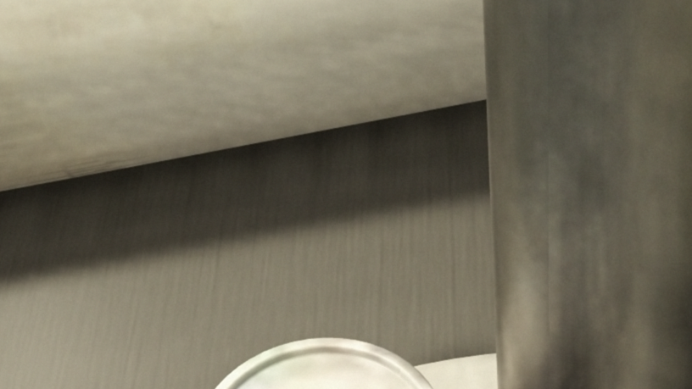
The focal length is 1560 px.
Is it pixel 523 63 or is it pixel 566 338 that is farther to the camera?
pixel 566 338

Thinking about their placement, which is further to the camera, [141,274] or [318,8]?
[141,274]

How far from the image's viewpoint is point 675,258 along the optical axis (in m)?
0.198

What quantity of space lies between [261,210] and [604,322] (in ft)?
0.729

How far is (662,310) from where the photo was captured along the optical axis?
20.5 cm

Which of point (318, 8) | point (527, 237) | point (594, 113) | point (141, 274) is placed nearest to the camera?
point (594, 113)

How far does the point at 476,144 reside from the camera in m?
0.437

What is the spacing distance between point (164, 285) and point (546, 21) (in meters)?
0.239

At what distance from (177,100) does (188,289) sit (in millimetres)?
51

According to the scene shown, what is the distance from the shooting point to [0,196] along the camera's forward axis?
17.21 inches

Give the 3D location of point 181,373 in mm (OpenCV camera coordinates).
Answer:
(-41, 44, 384)

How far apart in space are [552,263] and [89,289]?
221 millimetres

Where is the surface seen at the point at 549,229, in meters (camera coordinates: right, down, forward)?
(0.027, 0.005, 0.205)

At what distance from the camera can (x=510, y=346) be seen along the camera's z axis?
233 mm

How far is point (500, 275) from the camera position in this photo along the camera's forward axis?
22.6cm

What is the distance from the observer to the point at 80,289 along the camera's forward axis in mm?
408

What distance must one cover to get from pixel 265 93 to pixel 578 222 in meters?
0.199

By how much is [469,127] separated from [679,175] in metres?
0.254

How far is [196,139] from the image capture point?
1.327ft

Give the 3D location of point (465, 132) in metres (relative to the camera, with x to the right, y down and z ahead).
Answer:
(0.034, -0.017, 0.441)

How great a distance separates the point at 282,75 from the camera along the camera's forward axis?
38.7 centimetres

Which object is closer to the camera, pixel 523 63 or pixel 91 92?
pixel 523 63

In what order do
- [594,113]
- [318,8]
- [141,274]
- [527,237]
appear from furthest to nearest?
[141,274], [318,8], [527,237], [594,113]
